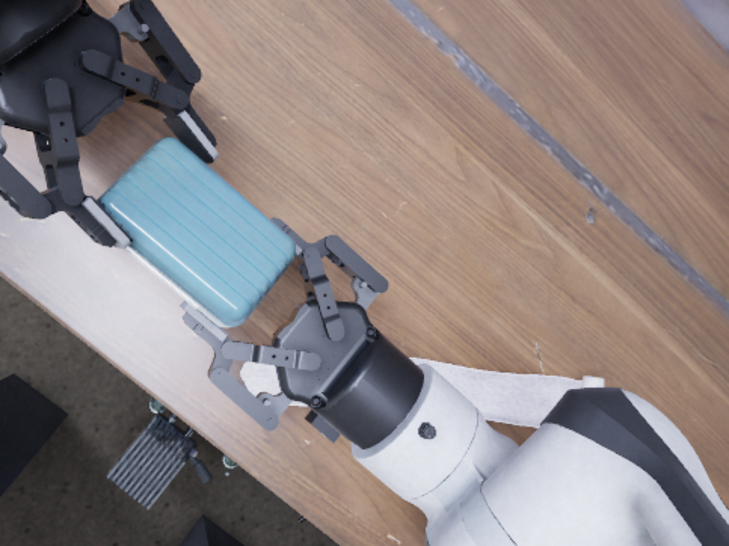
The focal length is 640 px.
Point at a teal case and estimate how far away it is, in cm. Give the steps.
Location: (183, 198)
Edge pixels: (124, 172), (265, 295)
Size in pixels = sqrt((265 - 124)^2 + (295 - 172)^2) = 187 px
True size: about 11.7 cm
Depth = focal length * true size / size in pixels = 640 * 11.7 / 187 = 40.0 cm
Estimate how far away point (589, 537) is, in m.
0.356
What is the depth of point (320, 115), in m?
0.652
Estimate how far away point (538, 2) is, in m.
0.736
